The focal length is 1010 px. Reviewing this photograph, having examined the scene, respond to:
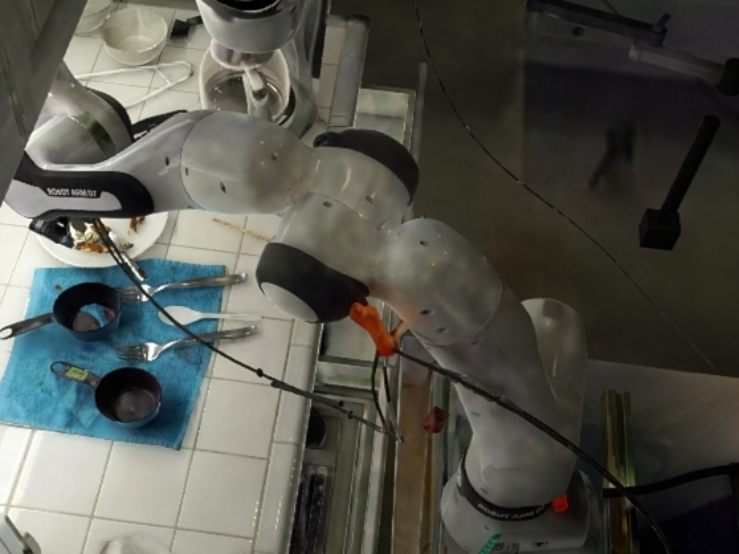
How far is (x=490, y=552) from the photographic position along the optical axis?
4.665ft

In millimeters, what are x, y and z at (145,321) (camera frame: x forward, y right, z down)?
(1497, -332, 65)

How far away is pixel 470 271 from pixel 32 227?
0.691 meters

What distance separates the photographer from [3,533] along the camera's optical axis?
1.113 meters

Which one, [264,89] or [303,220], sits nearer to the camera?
[303,220]

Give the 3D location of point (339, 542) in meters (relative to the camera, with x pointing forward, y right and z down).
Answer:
(1.516, -0.044, 0.388)

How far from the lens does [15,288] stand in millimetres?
1524

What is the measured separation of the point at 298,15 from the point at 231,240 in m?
0.367

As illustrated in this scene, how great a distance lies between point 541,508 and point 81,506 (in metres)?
0.601

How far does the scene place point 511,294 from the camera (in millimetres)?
1083

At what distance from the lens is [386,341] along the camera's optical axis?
103.7 cm

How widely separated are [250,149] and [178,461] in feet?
1.827

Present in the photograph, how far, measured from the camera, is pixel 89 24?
180.5cm

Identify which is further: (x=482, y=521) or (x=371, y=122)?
(x=371, y=122)

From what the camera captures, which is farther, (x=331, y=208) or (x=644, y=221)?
(x=644, y=221)

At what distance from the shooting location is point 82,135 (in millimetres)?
1208

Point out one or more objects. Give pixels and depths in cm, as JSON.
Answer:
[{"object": "coffee maker", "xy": [285, 3], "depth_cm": 160.0}]

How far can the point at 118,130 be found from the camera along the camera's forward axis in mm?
1236
